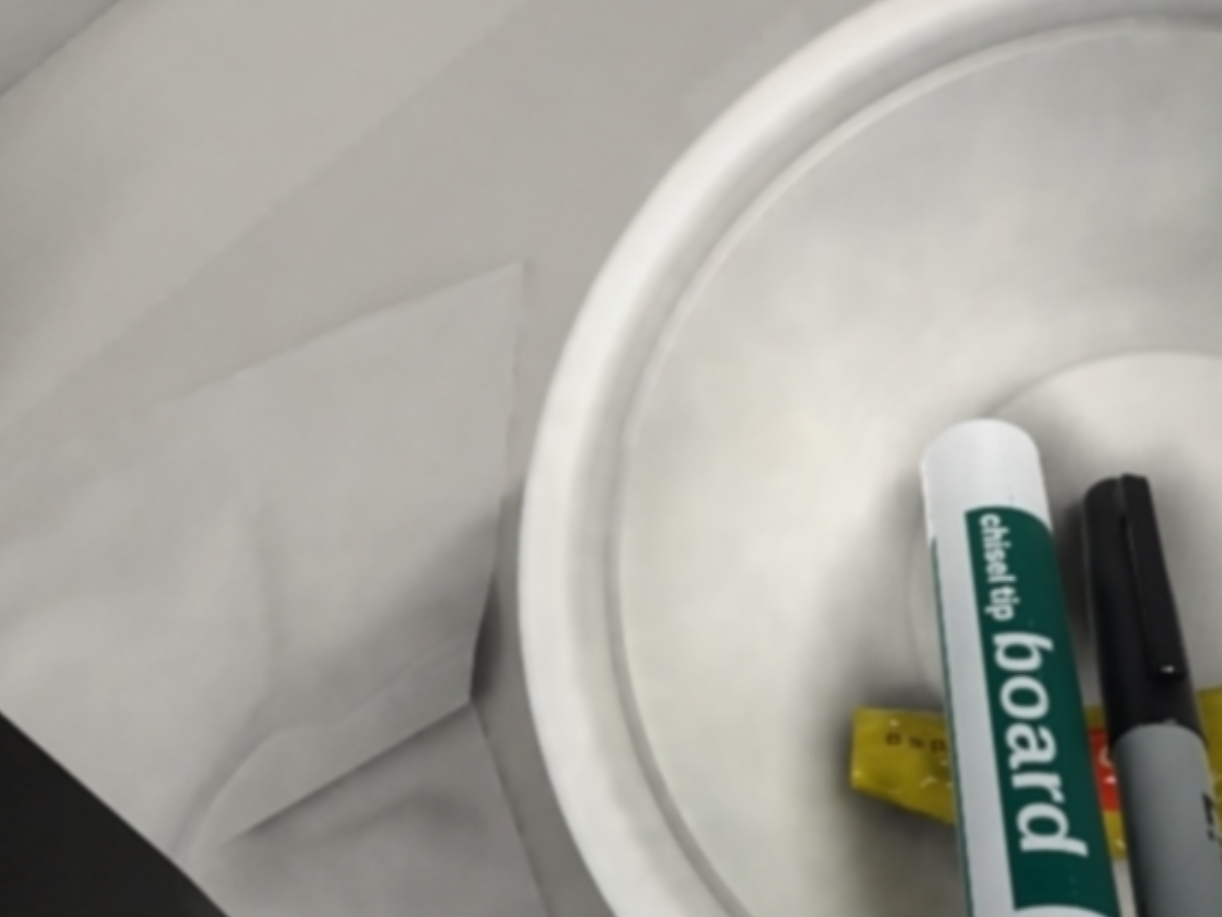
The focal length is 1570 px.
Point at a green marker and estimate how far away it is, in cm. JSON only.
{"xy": [1000, 780], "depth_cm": 18.4}
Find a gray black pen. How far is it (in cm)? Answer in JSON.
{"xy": [1161, 815], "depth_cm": 18.2}
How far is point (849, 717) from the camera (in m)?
0.240
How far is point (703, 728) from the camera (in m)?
0.221
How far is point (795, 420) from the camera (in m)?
0.244
